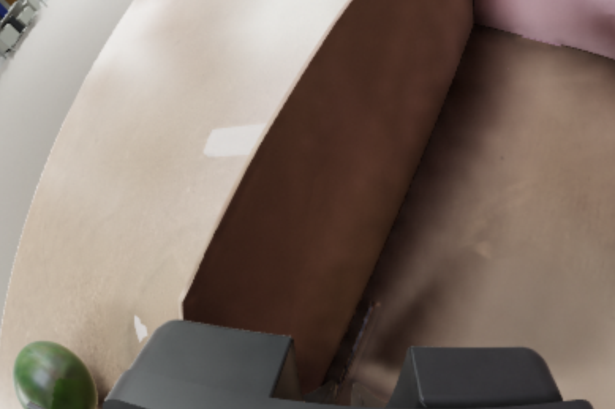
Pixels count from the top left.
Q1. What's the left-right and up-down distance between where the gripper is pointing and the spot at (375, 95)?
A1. Right 1 centimeter, up 11 centimeters

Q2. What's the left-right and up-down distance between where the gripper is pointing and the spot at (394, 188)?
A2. Right 2 centimeters, up 7 centimeters

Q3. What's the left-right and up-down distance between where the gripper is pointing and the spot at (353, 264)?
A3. Right 0 centimeters, up 4 centimeters

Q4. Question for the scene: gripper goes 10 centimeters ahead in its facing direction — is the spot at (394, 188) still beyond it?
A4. No

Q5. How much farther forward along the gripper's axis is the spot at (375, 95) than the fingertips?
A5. 3 centimeters

